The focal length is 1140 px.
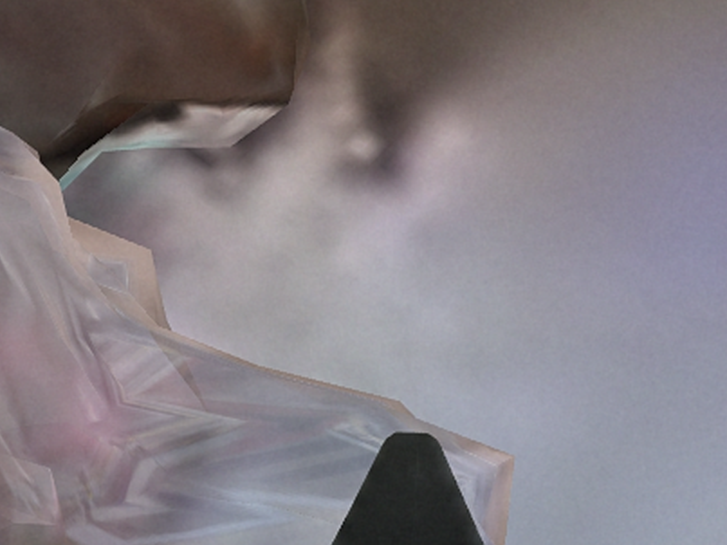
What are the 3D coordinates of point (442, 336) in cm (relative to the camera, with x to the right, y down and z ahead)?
(1.3, 1.1, 19.3)

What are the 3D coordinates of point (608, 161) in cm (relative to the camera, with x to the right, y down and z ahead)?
(4.5, -2.0, 20.7)

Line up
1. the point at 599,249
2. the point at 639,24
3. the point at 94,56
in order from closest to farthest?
1. the point at 94,56
2. the point at 599,249
3. the point at 639,24

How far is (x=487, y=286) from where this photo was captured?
197mm

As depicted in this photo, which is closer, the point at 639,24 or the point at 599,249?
the point at 599,249

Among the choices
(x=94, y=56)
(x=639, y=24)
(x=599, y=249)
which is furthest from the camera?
(x=639, y=24)

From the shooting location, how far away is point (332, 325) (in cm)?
19.5

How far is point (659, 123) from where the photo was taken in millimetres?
211

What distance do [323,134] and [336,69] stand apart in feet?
0.051

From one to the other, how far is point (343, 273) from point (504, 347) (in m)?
0.031

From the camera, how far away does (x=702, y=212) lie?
0.201m

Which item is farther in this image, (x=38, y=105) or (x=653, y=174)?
(x=653, y=174)

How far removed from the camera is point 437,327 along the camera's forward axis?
19.4cm

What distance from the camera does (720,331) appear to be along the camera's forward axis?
7.46 inches

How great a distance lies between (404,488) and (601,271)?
107 mm

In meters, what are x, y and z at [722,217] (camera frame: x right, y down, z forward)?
(0.064, -0.010, 0.200)

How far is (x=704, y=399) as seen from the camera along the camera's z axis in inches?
7.24

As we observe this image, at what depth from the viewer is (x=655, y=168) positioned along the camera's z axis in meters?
0.206

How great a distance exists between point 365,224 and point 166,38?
0.171 feet

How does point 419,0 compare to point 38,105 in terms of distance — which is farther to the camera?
point 419,0

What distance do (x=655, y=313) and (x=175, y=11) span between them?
9.2 centimetres

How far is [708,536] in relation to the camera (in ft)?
0.569
